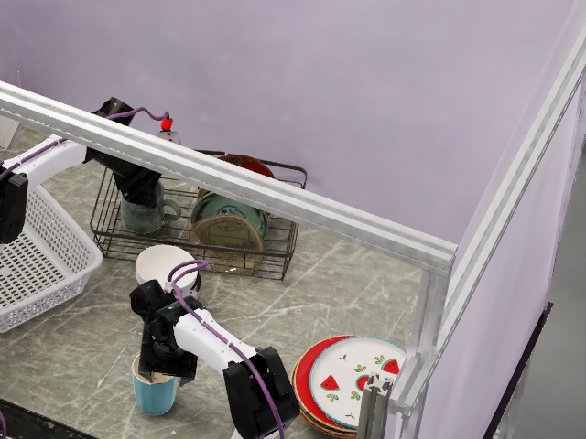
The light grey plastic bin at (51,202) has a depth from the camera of eleven feet.
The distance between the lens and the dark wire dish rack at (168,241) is eleven feet.
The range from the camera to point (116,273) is eleven feet.
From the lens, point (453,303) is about seven feet away.
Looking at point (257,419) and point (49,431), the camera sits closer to point (257,419).
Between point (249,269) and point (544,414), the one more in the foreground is point (249,269).
